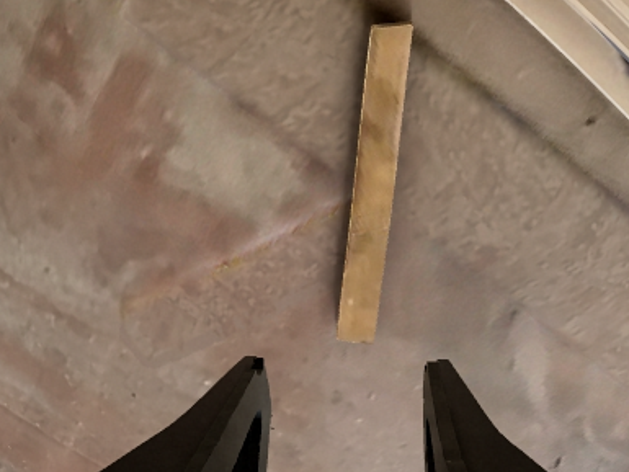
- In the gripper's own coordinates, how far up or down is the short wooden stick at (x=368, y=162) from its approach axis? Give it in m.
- Up 0.026 meters.
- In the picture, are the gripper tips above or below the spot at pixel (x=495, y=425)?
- Above.
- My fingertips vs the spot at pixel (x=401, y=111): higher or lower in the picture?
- Lower.
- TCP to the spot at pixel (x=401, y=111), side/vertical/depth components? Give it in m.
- Right 0.013 meters, up 0.040 meters and forward 0.057 meters.
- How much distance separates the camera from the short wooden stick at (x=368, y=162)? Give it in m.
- 0.171 meters.
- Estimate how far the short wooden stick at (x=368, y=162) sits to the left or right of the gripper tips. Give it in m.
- Right 0.004 meters.
